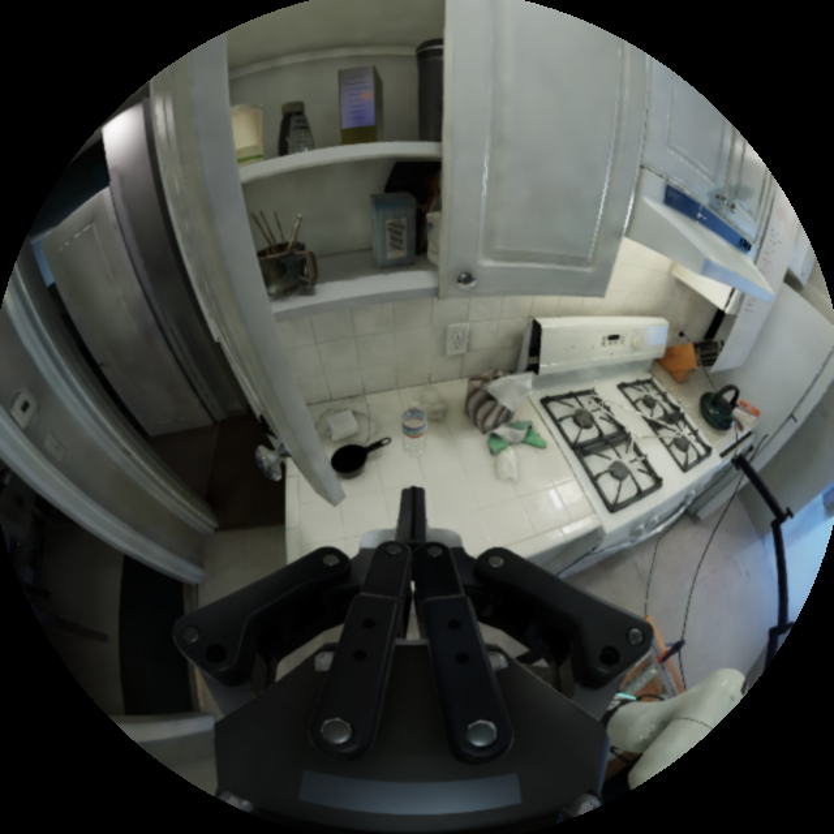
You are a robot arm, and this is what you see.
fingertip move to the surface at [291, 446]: 2.9 in to the left, 0.4 in up and 1.6 in forward
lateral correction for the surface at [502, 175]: right
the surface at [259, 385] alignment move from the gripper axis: 2.9 in to the left and 2.1 in up
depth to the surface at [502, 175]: 12.1 in
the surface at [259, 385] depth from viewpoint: 5.0 in
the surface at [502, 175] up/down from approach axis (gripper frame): 12.1 in up
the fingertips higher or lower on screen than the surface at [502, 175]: lower
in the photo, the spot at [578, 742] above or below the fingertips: below
